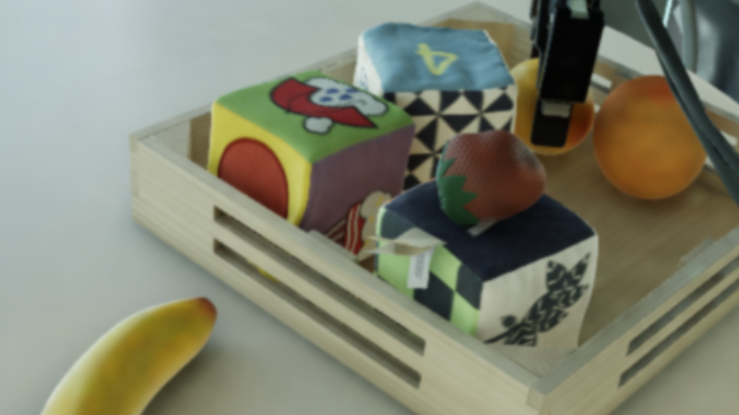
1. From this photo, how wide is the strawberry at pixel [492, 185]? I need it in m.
0.049 m.
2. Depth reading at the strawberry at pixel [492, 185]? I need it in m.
0.535 m.
